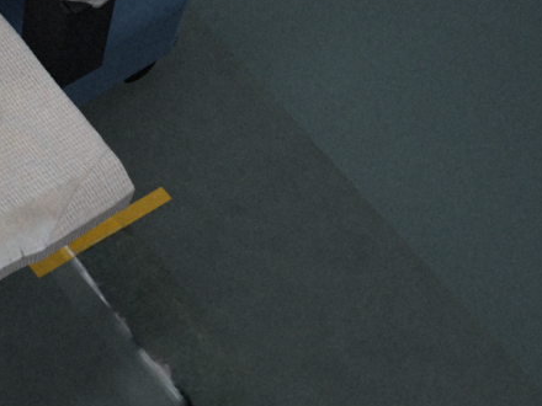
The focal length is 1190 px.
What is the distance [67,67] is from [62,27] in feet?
0.59

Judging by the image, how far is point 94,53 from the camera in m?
2.85

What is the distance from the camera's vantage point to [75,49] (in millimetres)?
2767

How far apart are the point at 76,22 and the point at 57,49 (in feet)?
0.35

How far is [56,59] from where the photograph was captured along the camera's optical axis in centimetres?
277.0

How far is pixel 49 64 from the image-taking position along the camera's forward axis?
281.3cm

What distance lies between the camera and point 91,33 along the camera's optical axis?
2.76 m

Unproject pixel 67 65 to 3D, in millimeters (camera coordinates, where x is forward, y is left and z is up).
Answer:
(2806, 479, 323)

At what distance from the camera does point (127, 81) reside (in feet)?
11.01

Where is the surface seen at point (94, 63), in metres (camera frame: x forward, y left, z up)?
(2.900, 0.429, 0.340)

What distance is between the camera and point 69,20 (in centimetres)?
262.3

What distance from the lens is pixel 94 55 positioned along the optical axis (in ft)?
9.40

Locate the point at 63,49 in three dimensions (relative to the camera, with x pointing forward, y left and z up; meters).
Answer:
(2.723, 0.473, 0.350)

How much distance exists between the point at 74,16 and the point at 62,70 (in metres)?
0.25

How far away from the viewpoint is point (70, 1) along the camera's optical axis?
2592mm
